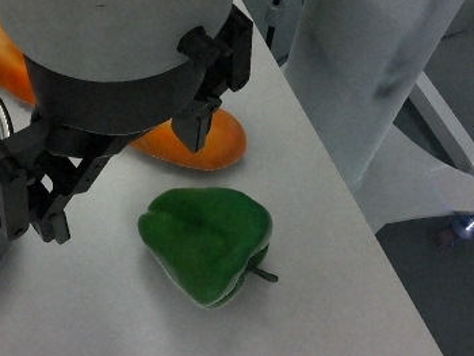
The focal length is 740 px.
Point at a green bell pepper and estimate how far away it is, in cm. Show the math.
Pixel: (222, 237)
Edge pixels: (159, 264), (270, 214)
Apparent size = sqrt((270 - 159)^2 + (264 - 214)^2) = 122 px
Physical size ≈ 8.1 cm
Distance = focal length * physical size / apparent size = 740 * 8.1 / 122 = 49.1 cm
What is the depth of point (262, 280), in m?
0.53
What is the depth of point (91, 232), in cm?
55.3
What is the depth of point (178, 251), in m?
0.48
